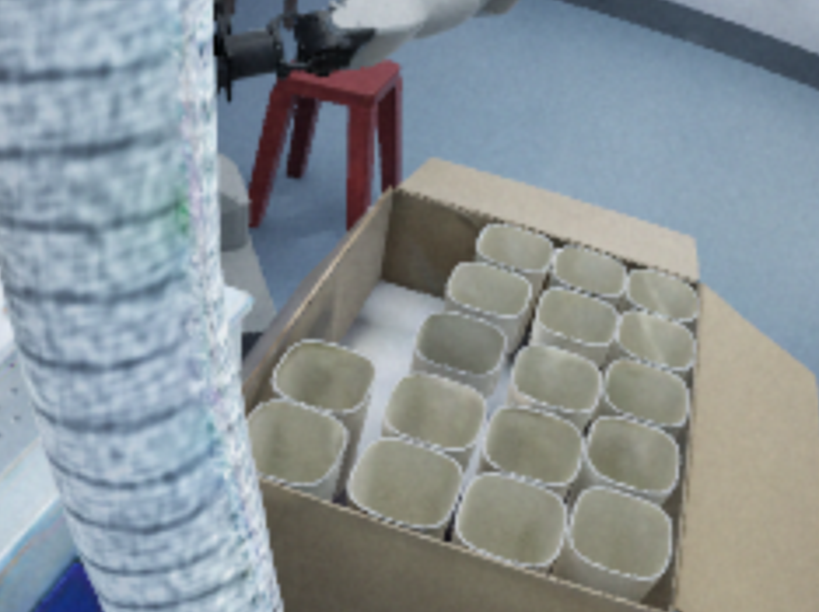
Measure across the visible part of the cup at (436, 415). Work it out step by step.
True size ≈ 11.4 cm
Edge pixels: (389, 393), (479, 436)
Size in pixels = √((479 - 389)² + (436 - 393)²) = 100 px
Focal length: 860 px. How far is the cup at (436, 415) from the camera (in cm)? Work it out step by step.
Depth = focal length · true size / size in pixels = 860 · 11.4 / 100 = 98.0 cm
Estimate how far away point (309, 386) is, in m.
1.008
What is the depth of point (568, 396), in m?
1.064
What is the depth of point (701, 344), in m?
1.080
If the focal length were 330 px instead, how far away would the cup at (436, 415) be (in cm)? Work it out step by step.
Depth = focal length · true size / size in pixels = 330 · 11.4 / 100 = 37.6 cm
